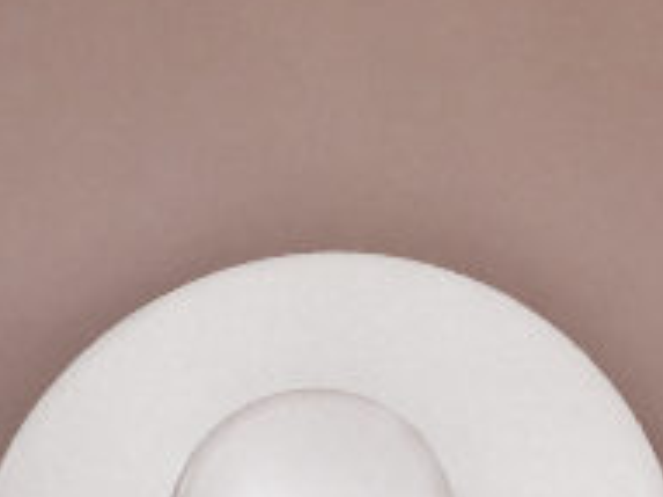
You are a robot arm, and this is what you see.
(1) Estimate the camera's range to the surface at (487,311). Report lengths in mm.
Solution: about 153 millimeters
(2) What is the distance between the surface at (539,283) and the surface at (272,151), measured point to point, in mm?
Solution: about 29 millimeters
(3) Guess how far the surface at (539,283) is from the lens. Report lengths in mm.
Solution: about 162 millimeters
